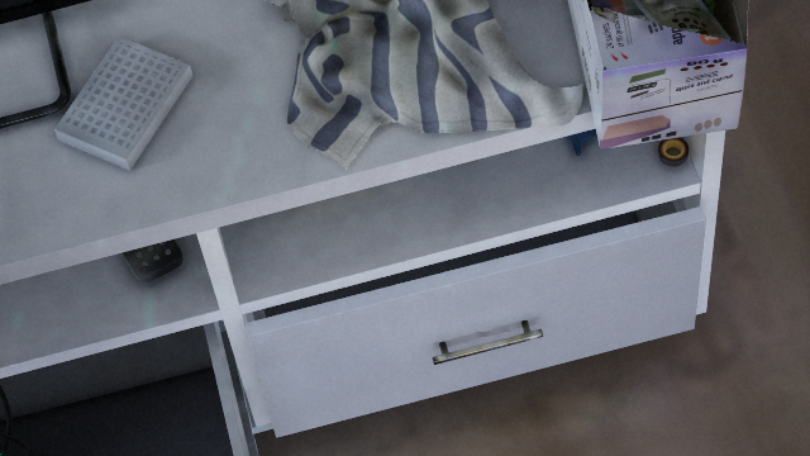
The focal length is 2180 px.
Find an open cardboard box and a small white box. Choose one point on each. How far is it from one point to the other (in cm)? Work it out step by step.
Open cardboard box: pixel (649, 98), depth ≈ 207.8 cm
Small white box: pixel (94, 123), depth ≈ 217.9 cm
Gap across the image ≈ 54.5 cm
Depth gap = 217.9 - 207.8 = 10.1 cm
Straight-line distance = √(gap across the image² + depth gap²) = √(54.5² + 10.1²) = 55.4 cm
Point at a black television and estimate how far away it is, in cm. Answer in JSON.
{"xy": [12, 14], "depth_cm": 222.0}
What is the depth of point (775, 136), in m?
2.828
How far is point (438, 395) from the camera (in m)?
2.676
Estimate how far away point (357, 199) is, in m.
2.375
